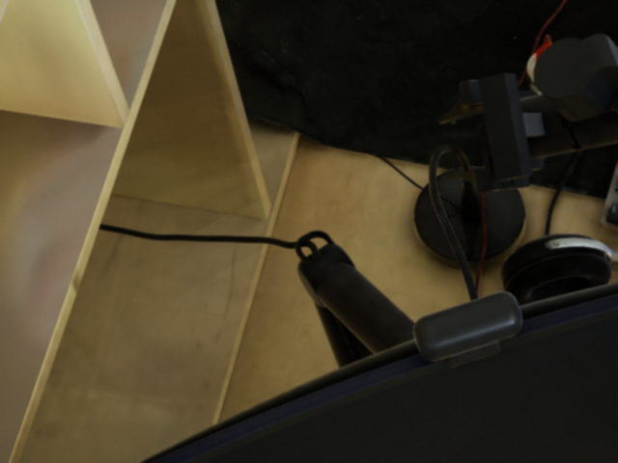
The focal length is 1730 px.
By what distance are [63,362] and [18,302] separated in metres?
0.515

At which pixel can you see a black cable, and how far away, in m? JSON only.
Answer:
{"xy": [179, 238], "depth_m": 1.671}

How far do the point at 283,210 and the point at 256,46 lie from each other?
0.206m

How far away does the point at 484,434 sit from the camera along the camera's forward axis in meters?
1.263

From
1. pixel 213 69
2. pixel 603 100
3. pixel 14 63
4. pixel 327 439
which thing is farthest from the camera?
pixel 213 69

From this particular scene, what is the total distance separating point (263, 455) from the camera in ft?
3.868

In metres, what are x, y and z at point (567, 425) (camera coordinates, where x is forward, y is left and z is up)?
(1.286, -0.192, -0.145)

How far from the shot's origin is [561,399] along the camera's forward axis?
1.252 meters

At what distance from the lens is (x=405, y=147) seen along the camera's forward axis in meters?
1.889

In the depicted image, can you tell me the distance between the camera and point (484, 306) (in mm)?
1136

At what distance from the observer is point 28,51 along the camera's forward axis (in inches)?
50.55

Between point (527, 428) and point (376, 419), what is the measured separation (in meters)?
0.140

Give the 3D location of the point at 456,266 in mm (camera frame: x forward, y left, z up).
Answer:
(1804, -154, -37)

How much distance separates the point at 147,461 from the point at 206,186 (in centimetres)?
69.8

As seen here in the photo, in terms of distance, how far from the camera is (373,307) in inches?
56.64

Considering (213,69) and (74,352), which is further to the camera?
(74,352)

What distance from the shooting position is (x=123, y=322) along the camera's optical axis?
1.802 meters

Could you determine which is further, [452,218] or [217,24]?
[452,218]
